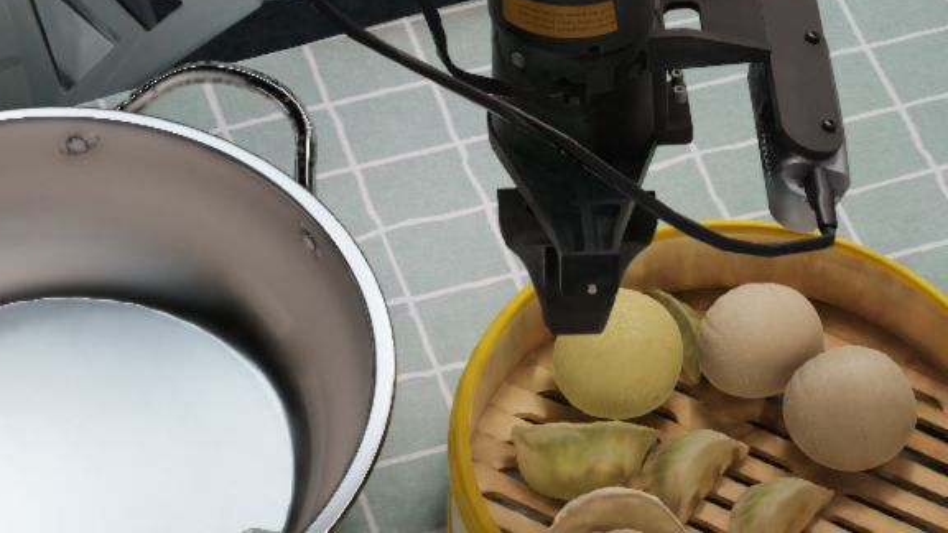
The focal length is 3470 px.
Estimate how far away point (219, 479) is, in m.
1.38
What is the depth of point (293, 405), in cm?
140.6
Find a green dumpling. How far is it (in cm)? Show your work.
Pixel: (580, 468)
Endpoints: (516, 460), (641, 460)
Span in the image = 641 - 516 = 125 px
Real span: about 4.8 cm
Distance from the camera = focal length * real span / span in the image = 3470 * 4.8 / 125 = 133.2 cm
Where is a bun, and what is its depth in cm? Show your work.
Pixel: (848, 412)
Endpoints: (791, 438), (908, 380)
Span in the image = sqrt((908 - 791)^2 + (438 - 380)^2) = 131 px
Real span: about 5.0 cm
Distance from the camera = focal length * real span / span in the image = 3470 * 5.0 / 131 = 132.4 cm
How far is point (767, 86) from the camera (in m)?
1.17
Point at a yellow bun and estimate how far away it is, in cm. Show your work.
Pixel: (650, 339)
Endpoints: (570, 401), (674, 319)
Span in the image = sqrt((674 - 570)^2 + (401 - 319)^2) = 132 px
Real span: about 5.2 cm
Distance from the camera = focal length * real span / span in the image = 3470 * 5.2 / 132 = 136.7 cm
